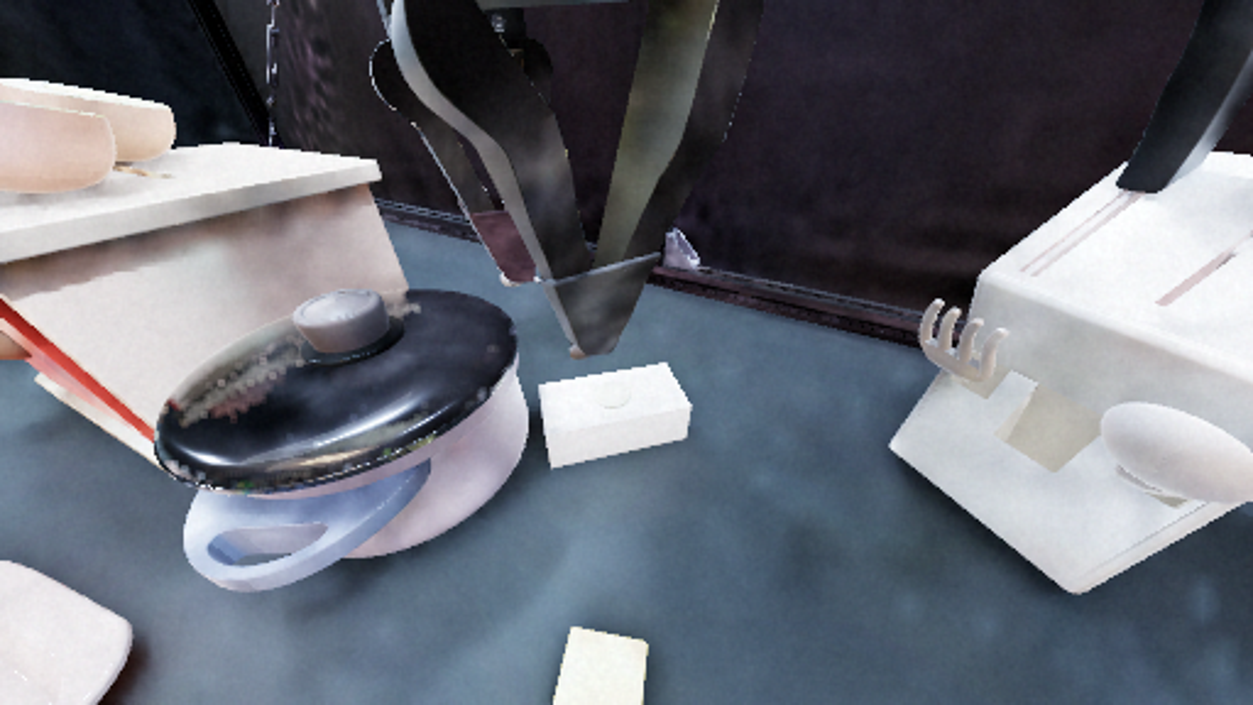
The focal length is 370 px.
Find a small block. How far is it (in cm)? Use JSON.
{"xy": [600, 405], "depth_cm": 17.5}
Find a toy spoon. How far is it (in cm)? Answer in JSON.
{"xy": [1193, 466], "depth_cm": 8.1}
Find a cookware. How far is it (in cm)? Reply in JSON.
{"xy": [331, 392], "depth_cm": 11.4}
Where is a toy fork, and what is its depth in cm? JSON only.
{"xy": [982, 368], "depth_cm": 11.2}
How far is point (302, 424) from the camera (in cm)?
10.4
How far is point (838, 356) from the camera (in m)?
0.249
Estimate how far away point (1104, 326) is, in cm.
9.6
